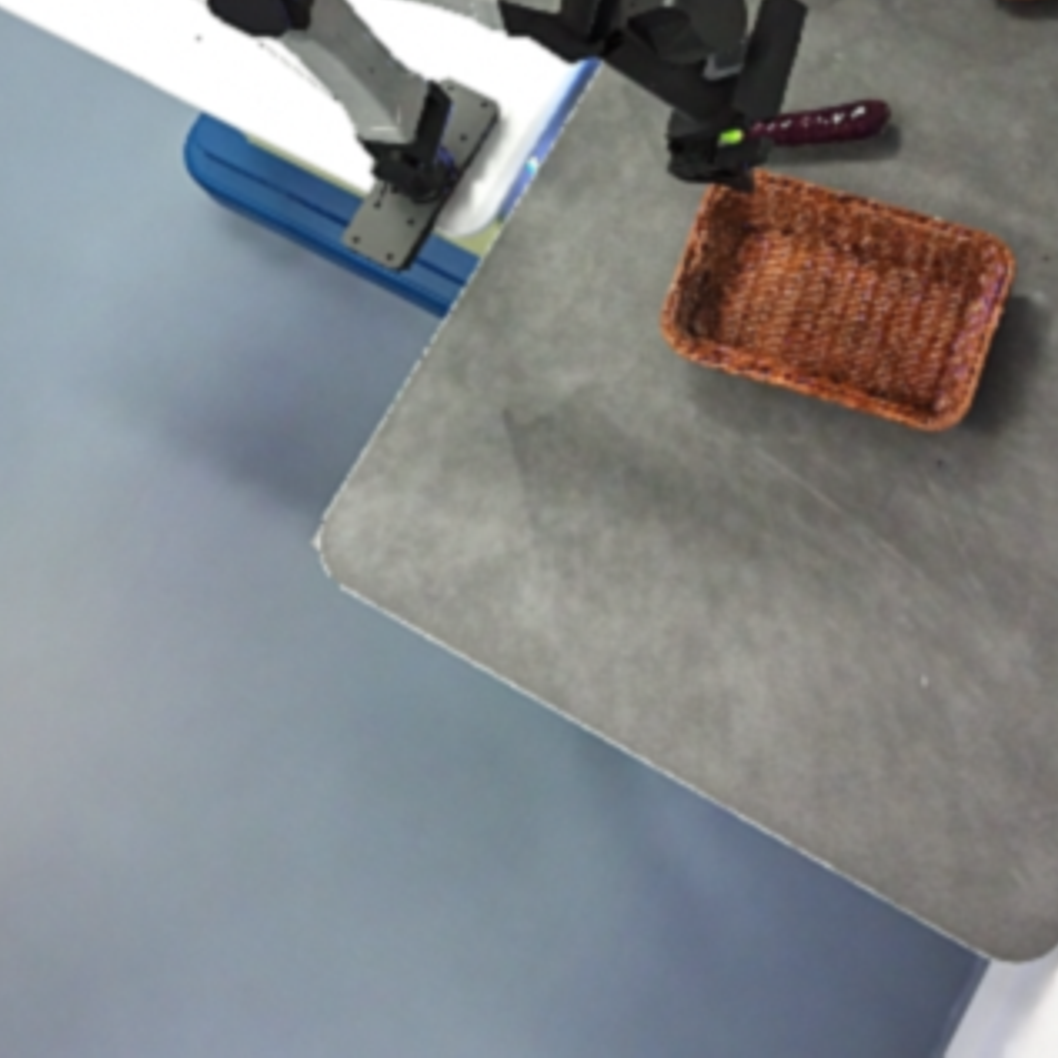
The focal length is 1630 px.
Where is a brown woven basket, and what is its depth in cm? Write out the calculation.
Pixel: (712, 328)
Endpoints: (684, 251), (991, 342)
Size in pixels = √((991 − 684)² + (342 − 251)²) = 320 px
Actual size ≈ 29.0 cm
Distance = focal length × actual size ÷ size in pixels = 1630 × 29.0 ÷ 320 = 147.7 cm
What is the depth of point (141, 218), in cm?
251.1
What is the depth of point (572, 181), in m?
1.608
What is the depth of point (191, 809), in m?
2.241
